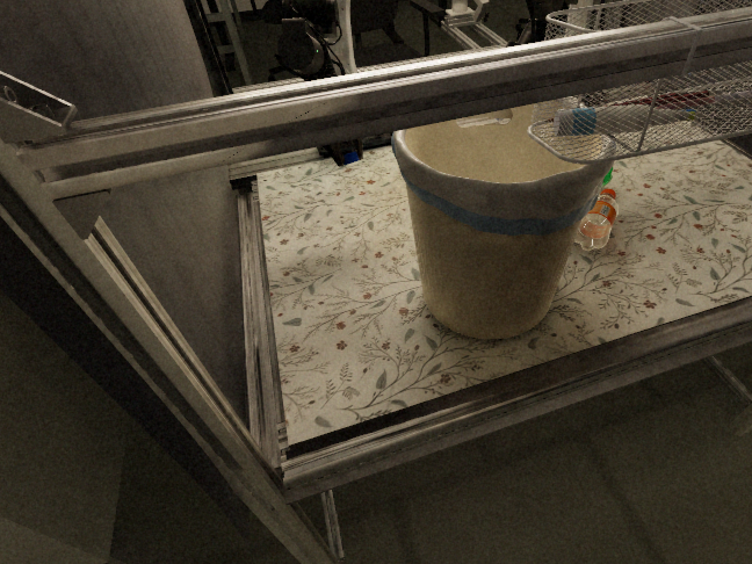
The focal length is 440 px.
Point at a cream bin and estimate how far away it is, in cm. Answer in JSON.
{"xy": [496, 267], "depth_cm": 56.8}
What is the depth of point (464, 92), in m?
0.297
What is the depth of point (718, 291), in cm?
75.4
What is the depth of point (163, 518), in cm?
124.5
